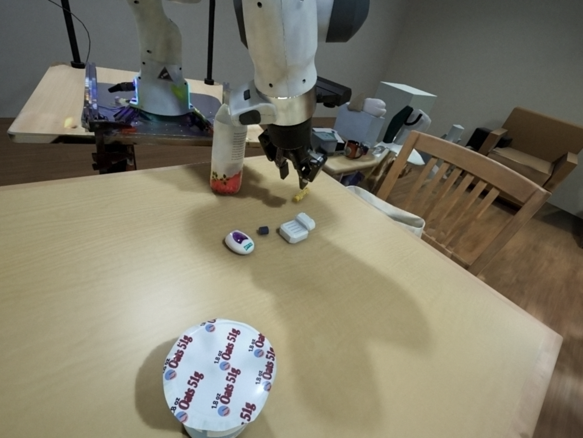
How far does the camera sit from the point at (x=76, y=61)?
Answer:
1136 mm
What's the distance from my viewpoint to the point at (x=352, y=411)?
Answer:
311 mm
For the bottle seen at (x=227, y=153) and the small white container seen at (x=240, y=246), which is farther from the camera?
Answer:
the bottle
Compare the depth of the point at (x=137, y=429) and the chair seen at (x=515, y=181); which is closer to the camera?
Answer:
the point at (x=137, y=429)
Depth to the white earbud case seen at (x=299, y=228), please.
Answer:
529 mm
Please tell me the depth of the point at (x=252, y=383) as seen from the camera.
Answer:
236 mm
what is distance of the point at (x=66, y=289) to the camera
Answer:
353 mm
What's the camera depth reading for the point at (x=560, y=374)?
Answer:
1355 mm
